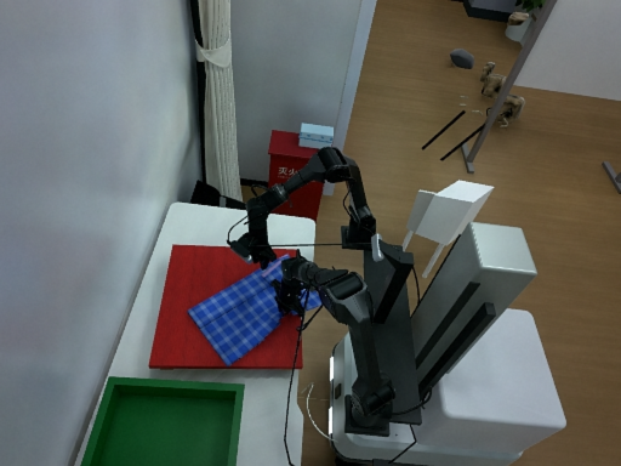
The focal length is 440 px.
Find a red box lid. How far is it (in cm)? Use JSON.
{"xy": [278, 143], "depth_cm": 239.5}
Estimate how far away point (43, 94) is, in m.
0.84
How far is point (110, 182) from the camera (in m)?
1.21
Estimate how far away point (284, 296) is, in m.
1.28
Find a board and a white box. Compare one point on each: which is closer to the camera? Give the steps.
Board: at (176, 337), depth ≈ 133.4 cm
White box: at (318, 134), depth ≈ 233.4 cm
Compare the depths: 133.4 < 233.4
Closer: board
